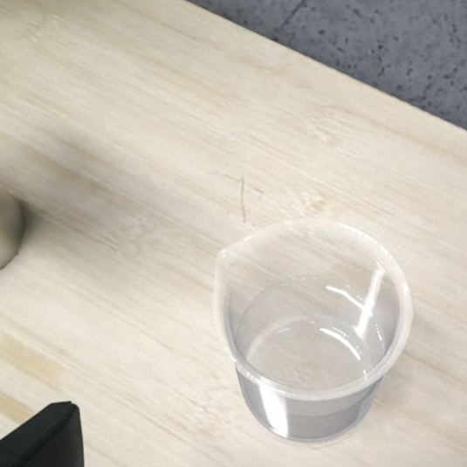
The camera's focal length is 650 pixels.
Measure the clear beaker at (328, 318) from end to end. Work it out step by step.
Actual span ≈ 4.7 cm
Edges: (231, 361), (409, 284)
Apparent span = sqrt((409 - 231)^2 + (361 - 284)^2) = 194 px
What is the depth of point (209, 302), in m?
0.222
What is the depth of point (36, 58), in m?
0.264
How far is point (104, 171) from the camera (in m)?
0.243
